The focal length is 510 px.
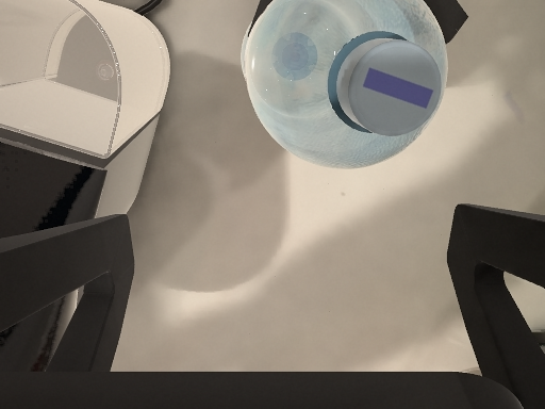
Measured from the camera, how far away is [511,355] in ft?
0.288

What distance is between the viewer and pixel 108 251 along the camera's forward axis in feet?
0.317

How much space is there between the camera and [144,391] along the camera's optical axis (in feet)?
0.101

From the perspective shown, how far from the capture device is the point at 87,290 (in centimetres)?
10.0

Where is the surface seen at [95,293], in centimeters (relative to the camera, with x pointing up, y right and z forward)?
(-1.8, -3.5, 10.0)

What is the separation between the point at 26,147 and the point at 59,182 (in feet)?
0.072

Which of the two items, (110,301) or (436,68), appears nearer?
(110,301)

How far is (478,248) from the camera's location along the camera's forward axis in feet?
0.314

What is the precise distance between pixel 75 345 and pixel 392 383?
77 mm

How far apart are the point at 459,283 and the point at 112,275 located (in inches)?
2.78

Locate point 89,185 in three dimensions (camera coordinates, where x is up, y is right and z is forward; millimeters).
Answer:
(9, -87, 242)

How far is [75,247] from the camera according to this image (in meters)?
0.082

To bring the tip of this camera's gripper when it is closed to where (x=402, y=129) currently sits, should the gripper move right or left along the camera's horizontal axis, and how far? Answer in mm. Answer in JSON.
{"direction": "right", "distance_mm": 35}

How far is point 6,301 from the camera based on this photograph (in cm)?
6.3

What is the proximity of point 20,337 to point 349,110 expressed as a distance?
0.592 feet

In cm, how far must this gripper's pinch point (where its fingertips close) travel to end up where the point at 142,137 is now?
26.7

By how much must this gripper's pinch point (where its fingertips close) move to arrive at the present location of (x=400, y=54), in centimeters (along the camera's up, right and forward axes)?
(5.0, 3.3, 3.2)

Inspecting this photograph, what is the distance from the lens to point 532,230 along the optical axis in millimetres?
77

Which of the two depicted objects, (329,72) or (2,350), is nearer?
(329,72)

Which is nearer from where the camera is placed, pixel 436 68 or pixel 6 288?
pixel 6 288

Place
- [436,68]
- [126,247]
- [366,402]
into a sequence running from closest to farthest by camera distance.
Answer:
[366,402], [126,247], [436,68]

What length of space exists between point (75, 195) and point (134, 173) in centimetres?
13.5

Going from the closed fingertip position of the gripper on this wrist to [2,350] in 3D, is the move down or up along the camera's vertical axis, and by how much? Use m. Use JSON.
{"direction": "down", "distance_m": 0.057}

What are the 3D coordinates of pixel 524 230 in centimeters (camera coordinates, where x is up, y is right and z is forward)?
(-0.4, 3.9, 8.0)

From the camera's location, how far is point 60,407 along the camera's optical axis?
0.030 metres

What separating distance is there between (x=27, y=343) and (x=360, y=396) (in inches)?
9.40

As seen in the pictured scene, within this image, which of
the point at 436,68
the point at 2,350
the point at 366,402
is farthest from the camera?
the point at 2,350
